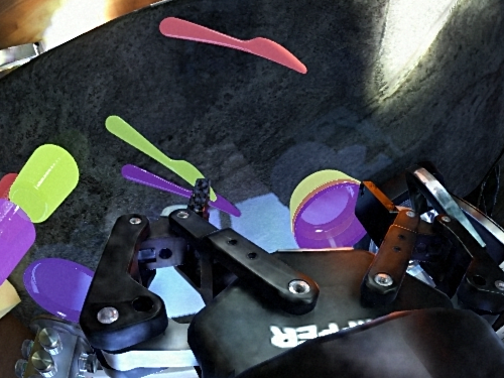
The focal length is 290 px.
> How far left/right must the TCP travel to sit in line with the green plastic knife @ (181, 168)? [inches]
Left: 3.7 in
> How far left/right must the TCP travel to sit in line with the purple plastic knife @ (159, 183)? [inches]
Left: 4.9 in
> How far left/right must the TCP travel to sit in line with the green cup @ (59, 168)? [inches]
Left: 9.5 in
